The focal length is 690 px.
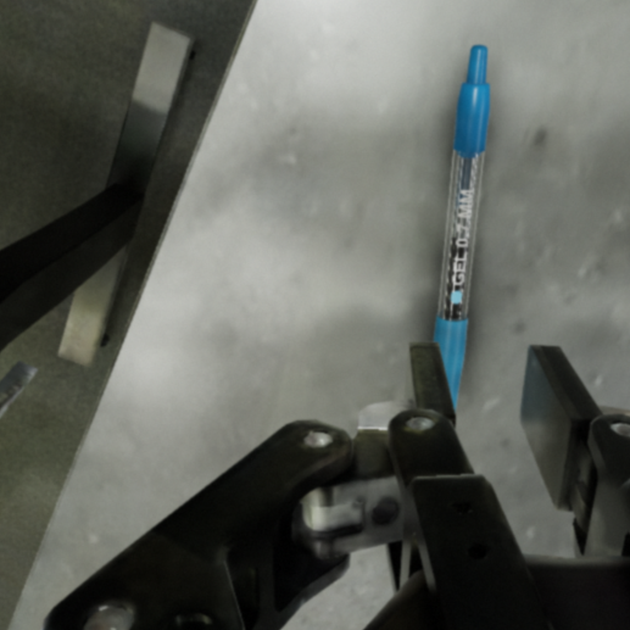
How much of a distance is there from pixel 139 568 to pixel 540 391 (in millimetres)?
97

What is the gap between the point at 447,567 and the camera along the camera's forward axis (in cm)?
8.4

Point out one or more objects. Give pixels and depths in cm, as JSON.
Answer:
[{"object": "blue pen", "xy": [468, 165], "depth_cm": 21.9}]

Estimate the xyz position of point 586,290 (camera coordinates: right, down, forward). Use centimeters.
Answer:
(9.8, -0.9, 24.7)

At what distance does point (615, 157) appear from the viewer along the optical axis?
229 millimetres

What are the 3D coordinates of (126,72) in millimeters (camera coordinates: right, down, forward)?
(-313, -402, 1166)

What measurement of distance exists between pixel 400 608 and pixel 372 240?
0.170 m

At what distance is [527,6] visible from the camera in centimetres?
21.4

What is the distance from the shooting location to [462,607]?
78 millimetres

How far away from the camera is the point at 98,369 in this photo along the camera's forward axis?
4.513ft

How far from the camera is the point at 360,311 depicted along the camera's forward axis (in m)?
0.255

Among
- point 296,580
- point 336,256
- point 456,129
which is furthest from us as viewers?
point 336,256

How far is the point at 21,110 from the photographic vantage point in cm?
119.8

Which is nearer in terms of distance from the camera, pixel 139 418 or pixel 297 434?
pixel 297 434

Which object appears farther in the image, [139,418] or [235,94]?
[139,418]

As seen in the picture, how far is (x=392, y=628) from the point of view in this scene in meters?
0.084

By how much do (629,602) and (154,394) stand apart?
0.212 m

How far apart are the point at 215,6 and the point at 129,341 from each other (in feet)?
3.271
